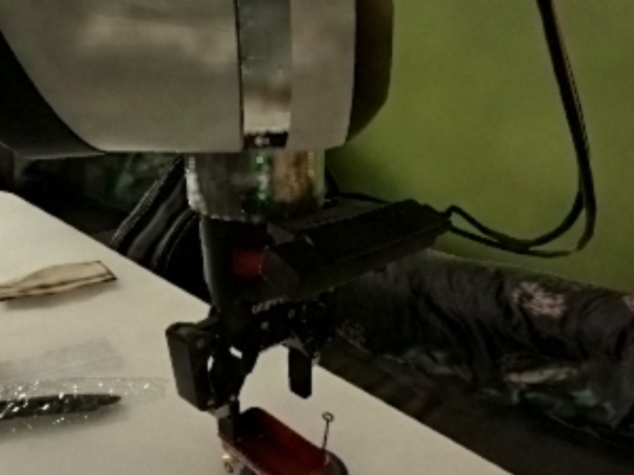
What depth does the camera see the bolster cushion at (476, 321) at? About 86.7 cm
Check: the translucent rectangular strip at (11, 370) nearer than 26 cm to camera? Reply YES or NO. NO
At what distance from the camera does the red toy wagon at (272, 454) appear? About 44.7 cm
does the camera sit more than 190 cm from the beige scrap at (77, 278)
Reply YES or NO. NO
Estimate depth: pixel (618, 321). About 72.3 cm
